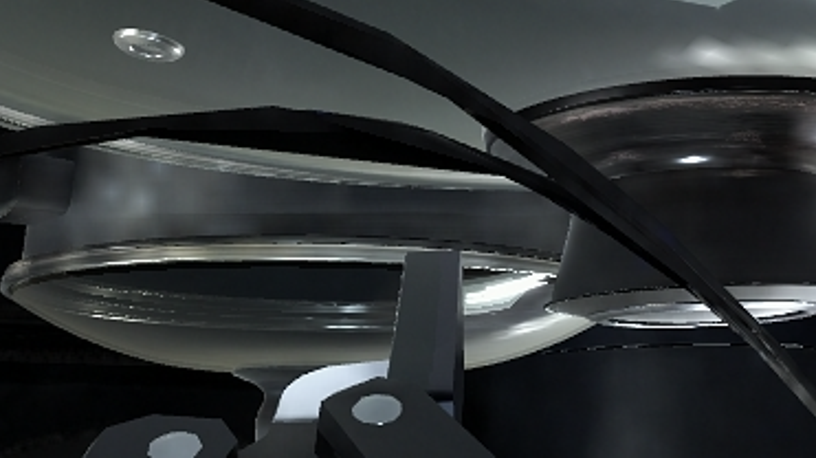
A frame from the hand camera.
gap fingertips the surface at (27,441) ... 0.38 metres
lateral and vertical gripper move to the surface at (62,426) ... 0.20 metres to the left / 0.19 metres down
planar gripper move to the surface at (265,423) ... 0.10 metres to the left / 0.12 metres down
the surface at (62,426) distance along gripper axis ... 0.26 metres
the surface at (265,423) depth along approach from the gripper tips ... 0.16 metres
